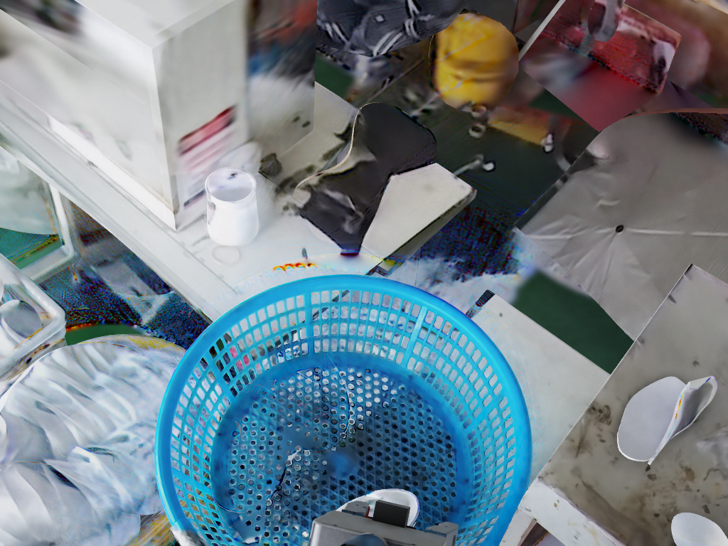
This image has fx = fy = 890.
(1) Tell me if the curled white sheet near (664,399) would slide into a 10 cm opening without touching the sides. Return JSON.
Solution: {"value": true}
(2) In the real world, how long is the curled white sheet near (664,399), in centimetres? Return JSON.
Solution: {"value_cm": 11}
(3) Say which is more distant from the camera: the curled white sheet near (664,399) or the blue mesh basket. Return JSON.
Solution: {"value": "blue mesh basket"}
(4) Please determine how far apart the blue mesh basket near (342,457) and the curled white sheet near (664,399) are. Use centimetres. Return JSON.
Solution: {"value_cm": 53}
